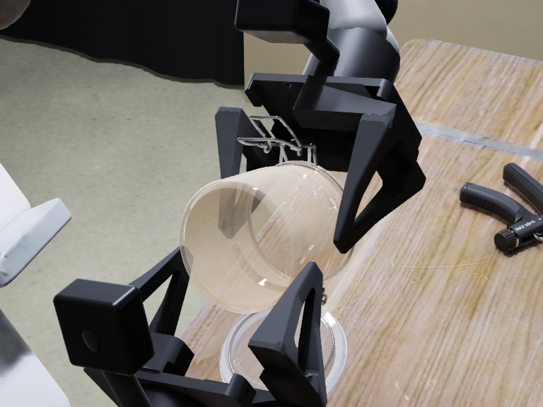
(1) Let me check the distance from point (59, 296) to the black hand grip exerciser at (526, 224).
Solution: 0.78 m.
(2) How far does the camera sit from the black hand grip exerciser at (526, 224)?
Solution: 1.33 m.
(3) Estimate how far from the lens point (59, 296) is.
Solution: 0.65 m.
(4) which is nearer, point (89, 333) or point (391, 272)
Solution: Point (89, 333).
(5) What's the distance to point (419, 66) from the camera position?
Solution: 1.66 m.
